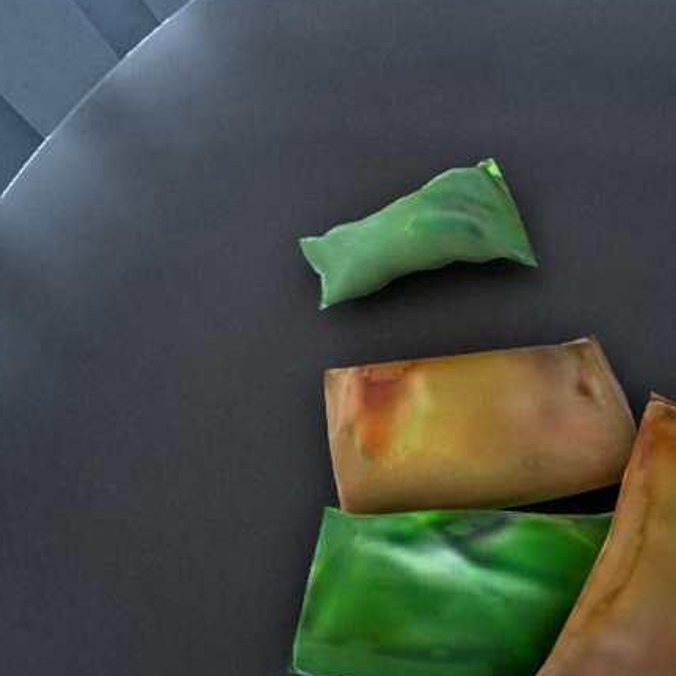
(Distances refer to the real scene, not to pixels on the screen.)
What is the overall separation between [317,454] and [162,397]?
43 millimetres

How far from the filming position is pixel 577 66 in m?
0.108

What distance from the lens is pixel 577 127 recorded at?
0.097m

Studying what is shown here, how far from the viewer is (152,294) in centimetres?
12.1

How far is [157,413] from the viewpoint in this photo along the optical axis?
0.100m

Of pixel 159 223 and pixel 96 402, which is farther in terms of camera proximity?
pixel 159 223

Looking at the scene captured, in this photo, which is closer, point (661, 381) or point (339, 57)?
point (661, 381)

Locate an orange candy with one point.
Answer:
(665, 552)

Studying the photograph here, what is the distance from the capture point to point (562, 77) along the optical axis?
0.108 metres

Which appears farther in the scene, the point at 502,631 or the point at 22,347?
the point at 22,347

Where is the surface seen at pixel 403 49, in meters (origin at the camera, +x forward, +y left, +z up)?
(0.141, -0.024, 0.103)

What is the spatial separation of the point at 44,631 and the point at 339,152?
15.0cm

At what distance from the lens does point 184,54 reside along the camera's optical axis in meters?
0.231

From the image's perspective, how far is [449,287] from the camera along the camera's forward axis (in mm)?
88

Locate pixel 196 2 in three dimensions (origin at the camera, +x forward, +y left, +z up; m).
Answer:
(0.314, 0.121, 0.295)

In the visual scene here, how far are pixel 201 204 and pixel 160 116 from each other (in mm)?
92

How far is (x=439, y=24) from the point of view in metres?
0.144

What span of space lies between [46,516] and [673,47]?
0.769 feet
